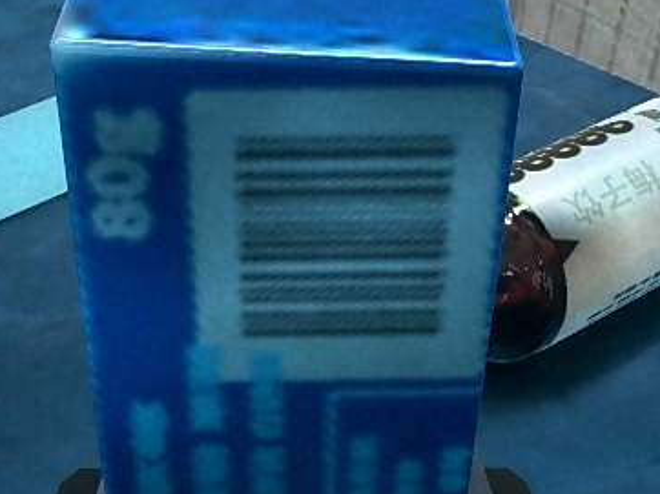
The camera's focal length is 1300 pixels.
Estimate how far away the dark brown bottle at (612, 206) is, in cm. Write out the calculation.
Physical size ≈ 6.2 cm
Opposite edges: (573, 135), (656, 286)
Size in pixels = √((656 − 573)² + (286 − 135)²) = 172 px
Distance from the camera = focal length × physical size ÷ size in pixels = 1300 × 6.2 ÷ 172 = 46.9 cm
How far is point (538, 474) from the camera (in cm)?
42.8
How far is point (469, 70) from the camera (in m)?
0.128
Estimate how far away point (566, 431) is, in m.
0.444
